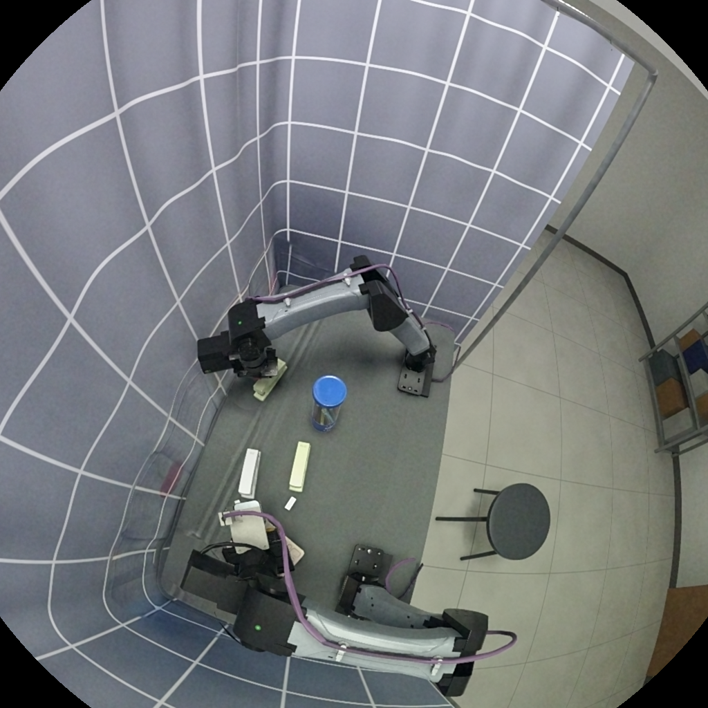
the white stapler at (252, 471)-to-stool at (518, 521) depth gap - 293 mm
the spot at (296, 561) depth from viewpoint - 575 mm
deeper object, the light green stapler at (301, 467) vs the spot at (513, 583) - the spot at (513, 583)
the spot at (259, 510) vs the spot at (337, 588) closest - the spot at (259, 510)
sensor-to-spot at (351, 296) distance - 475 mm
